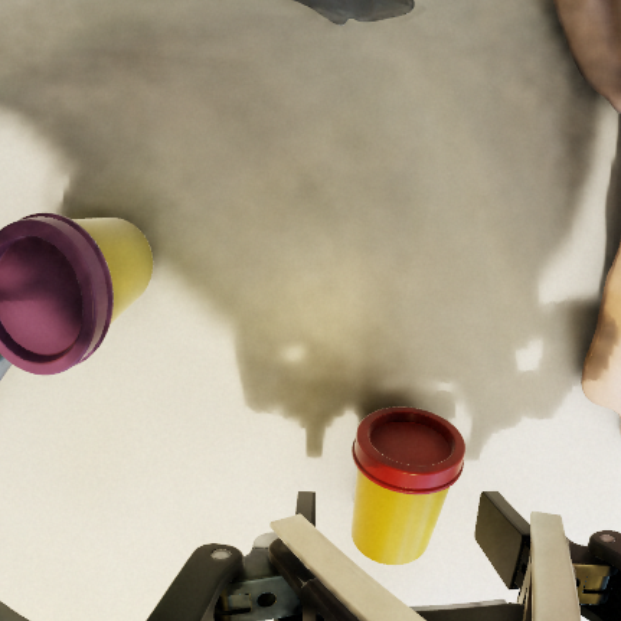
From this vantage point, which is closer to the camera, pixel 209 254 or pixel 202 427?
pixel 209 254

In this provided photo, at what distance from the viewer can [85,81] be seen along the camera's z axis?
0.14 meters

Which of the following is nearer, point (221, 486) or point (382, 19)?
point (382, 19)

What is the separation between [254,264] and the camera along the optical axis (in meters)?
0.16

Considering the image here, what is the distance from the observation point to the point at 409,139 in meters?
0.15

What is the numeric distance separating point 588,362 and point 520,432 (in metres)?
0.05

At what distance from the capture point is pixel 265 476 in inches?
7.48

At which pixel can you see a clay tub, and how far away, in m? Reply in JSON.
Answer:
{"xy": [418, 458], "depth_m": 0.149}

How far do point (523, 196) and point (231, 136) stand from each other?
0.358 ft

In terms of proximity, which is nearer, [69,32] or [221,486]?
[69,32]

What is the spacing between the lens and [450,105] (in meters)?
0.14

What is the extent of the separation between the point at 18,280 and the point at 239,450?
118 millimetres

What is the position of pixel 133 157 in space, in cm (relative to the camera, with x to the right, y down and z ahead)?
(-6.7, -6.1, 15.4)

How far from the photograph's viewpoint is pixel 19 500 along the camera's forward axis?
0.20 m

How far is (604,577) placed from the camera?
9.3 centimetres

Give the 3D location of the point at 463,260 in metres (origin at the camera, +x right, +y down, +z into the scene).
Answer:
(0.057, -0.020, 0.159)

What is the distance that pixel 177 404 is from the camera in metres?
0.18

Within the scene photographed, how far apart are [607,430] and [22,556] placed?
1.200ft
